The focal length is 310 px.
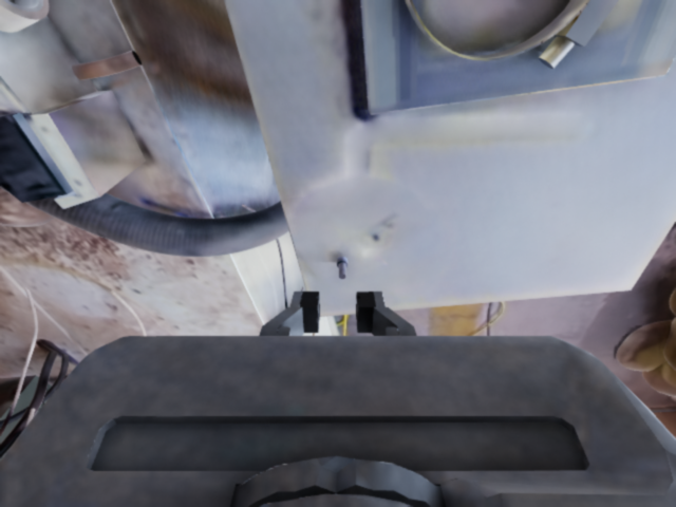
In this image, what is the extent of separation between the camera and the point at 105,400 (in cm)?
10.2

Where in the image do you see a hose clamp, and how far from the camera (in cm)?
(571, 26), 12.1 cm

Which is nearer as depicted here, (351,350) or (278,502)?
(278,502)

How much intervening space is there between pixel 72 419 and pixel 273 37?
167 mm

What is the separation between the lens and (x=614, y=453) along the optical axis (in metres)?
0.09

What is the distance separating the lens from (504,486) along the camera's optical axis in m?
0.07

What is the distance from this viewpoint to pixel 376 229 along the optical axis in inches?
8.23

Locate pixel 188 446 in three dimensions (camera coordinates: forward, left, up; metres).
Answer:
(0.091, 0.044, -0.057)

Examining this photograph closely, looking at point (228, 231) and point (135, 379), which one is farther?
point (228, 231)

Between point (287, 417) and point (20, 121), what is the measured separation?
33.6 cm

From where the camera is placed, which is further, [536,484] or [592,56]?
[592,56]

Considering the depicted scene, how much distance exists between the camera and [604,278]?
0.774 feet

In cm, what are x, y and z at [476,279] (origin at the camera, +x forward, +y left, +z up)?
(23.7, -10.7, -2.0)

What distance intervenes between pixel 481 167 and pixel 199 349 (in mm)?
175

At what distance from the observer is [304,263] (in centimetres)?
22.8

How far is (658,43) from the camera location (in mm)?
136

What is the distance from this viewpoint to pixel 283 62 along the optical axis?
149 millimetres

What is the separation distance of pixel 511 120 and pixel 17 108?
14.62 inches
